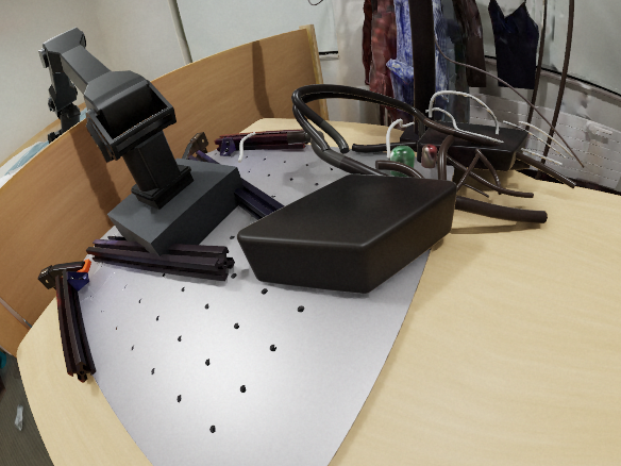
### Which of point (317, 12) and the power brick located at (325, 239) is at the front, depth-wise?
The power brick located at (325, 239).

### What's the distance from my viewpoint to point (135, 388)? A rough figure will do.
Approximately 19 cm.

### Compute the depth of point (54, 395) in camera coordinates. A rough figure will do.
Approximately 19 cm.

### In this picture, how far from the camera is point (219, 299)? A rough figure will do.
Approximately 25 cm.

### From the viewpoint of this shot, is point (449, 388) under 40 cm away? Answer yes or no.
Yes.

### How far from the camera would you say point (273, 351) is? A rough figure will do.
Approximately 21 cm.

### The power brick located at (325, 239) from point (54, 395), distance? A rough figure will do.
Approximately 36 cm.

